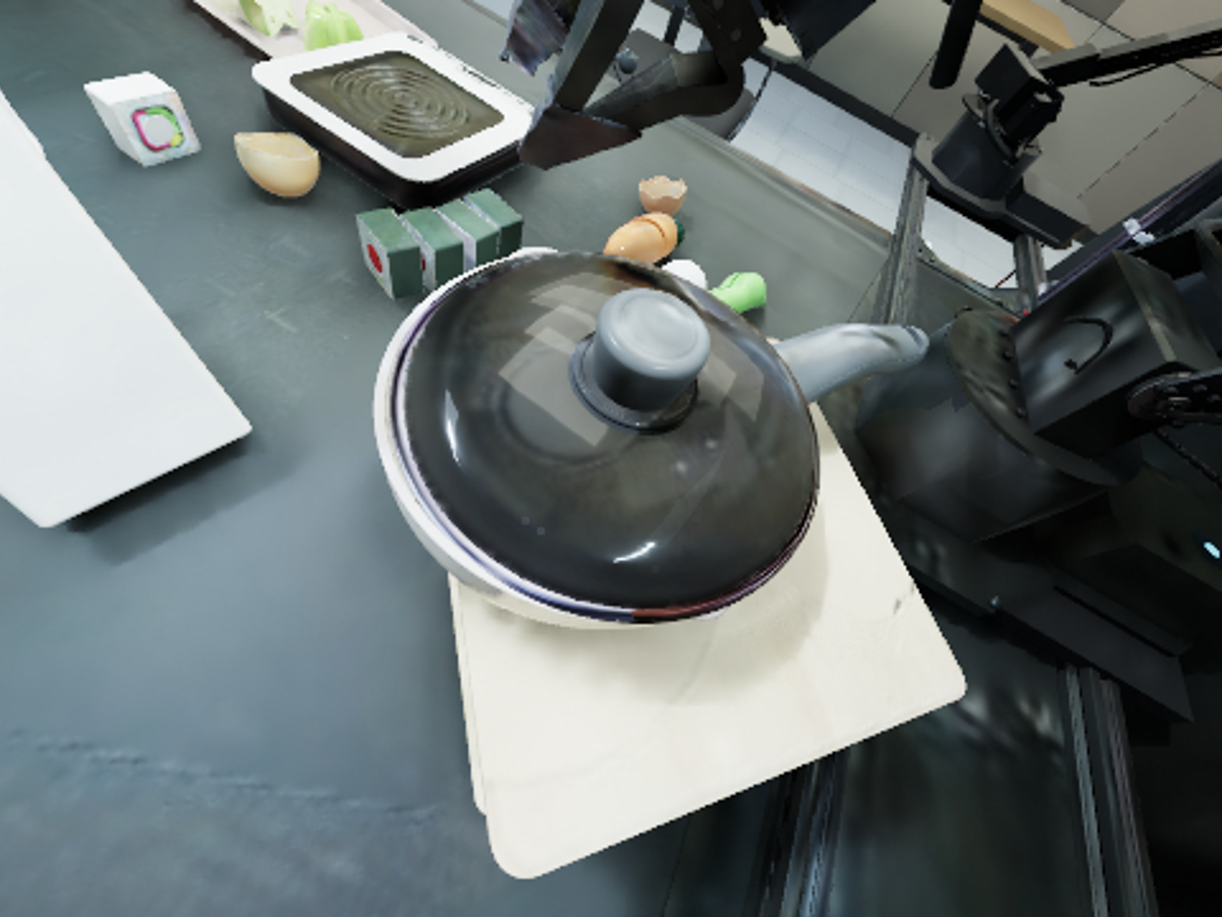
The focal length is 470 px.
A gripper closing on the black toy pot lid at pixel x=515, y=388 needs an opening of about 4 in.
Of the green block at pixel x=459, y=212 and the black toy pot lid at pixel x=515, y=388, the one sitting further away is the green block.
